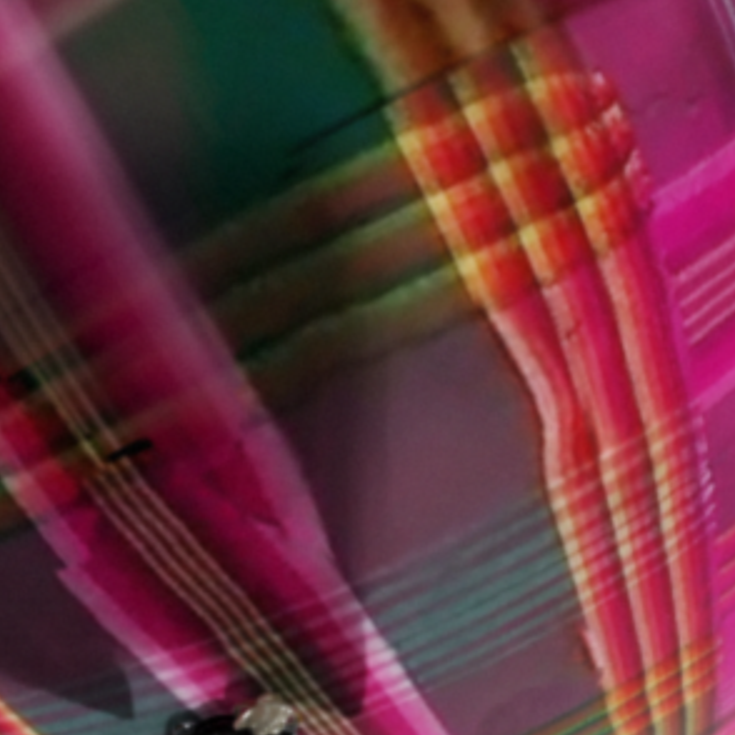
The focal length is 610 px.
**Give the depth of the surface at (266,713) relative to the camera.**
101 mm

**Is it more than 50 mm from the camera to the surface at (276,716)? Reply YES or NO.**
YES

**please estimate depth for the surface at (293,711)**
103 mm

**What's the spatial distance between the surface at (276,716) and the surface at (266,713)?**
2 mm

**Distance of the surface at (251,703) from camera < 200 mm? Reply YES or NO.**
YES

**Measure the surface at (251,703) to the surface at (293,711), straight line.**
8 mm

